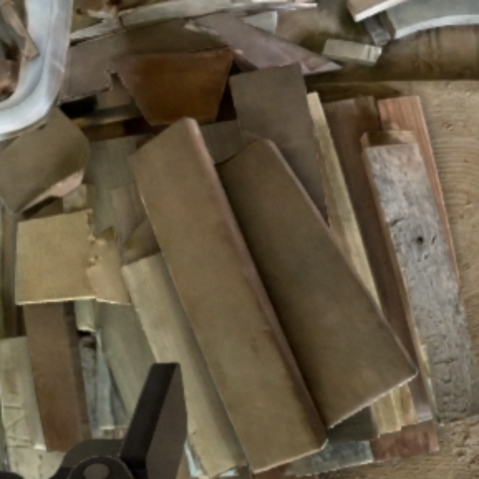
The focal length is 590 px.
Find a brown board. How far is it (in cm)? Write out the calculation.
Location: (252, 353)
Opposite edges: (157, 136), (291, 460)
Size in pixels = √((291 − 157)² + (460 − 136)²) = 351 px
Physical size ≈ 24.8 cm
Distance = focal length × physical size / size in pixels = 590 × 24.8 / 351 = 41.7 cm
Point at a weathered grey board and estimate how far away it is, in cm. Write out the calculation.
Location: (413, 193)
Opposite edges: (389, 144), (463, 419)
Size in pixels = √((463 − 389)² + (419 − 144)²) = 285 px
Physical size ≈ 22.9 cm
Distance = focal length × physical size / size in pixels = 590 × 22.9 / 285 = 47.4 cm
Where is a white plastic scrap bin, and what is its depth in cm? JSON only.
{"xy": [55, 78], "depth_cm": 42.8}
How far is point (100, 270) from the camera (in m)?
0.468
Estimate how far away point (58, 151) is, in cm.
49.7
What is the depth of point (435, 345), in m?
0.461
